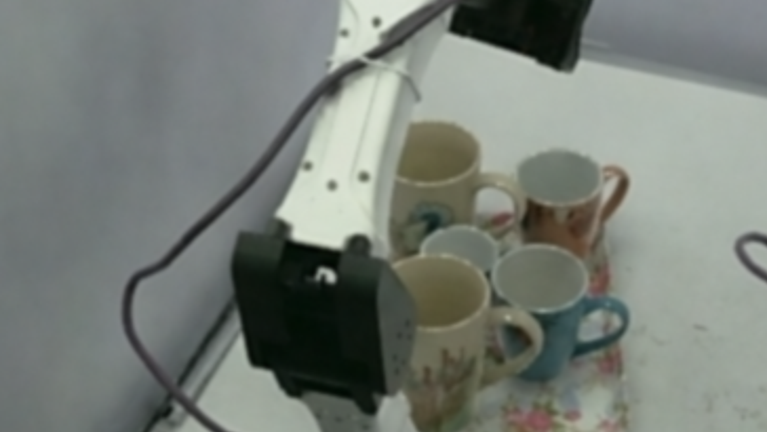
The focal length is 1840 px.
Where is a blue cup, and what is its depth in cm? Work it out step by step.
Location: (567, 304)
Edge pixels: (518, 248), (580, 356)
Span in the image = √((580 - 518)² + (356 - 248)²) = 125 px
Actual span ≈ 10.9 cm
Depth = focal length · actual span / span in the image = 1840 · 10.9 / 125 = 160.4 cm
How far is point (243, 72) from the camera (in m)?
1.678
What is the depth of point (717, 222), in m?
1.769
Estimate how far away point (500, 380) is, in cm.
154.8
